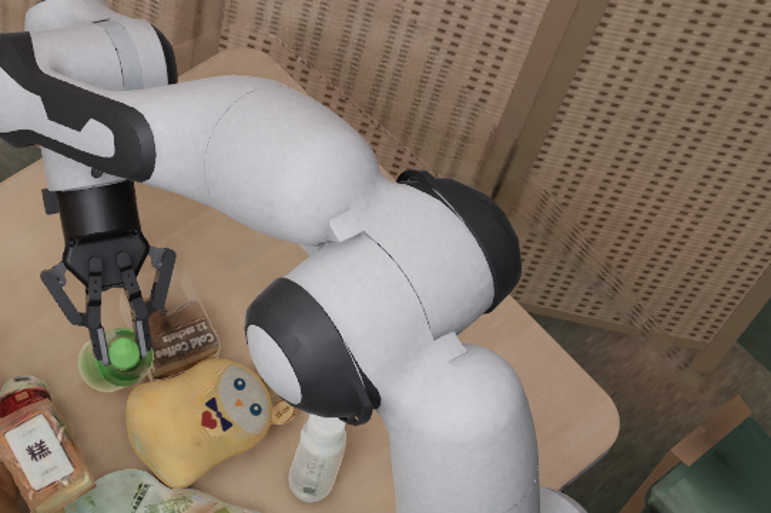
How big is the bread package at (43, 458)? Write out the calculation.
Actual size ≈ 11.5 cm
Edges: (15, 411), (70, 502)
Apparent size = √((70 - 15)² + (502 - 411)²) = 106 px
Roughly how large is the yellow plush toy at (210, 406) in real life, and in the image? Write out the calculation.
Actual size ≈ 16.3 cm
Edges: (135, 452), (259, 378)
Apparent size = √((259 - 135)² + (452 - 378)²) = 144 px
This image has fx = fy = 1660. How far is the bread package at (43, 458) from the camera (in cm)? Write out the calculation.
Distance from the camera = focal length · actual size / apparent size = 1660 · 11.5 / 106 = 180.1 cm
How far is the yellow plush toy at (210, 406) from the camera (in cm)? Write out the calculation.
Distance from the camera = focal length · actual size / apparent size = 1660 · 16.3 / 144 = 187.9 cm
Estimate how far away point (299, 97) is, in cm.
124.7
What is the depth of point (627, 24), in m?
2.09
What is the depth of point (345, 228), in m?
1.20
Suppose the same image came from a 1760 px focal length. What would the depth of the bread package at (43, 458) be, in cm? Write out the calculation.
Distance from the camera = focal length · actual size / apparent size = 1760 · 11.5 / 106 = 190.9 cm
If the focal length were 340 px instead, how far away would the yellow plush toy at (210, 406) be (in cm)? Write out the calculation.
Distance from the camera = focal length · actual size / apparent size = 340 · 16.3 / 144 = 38.5 cm
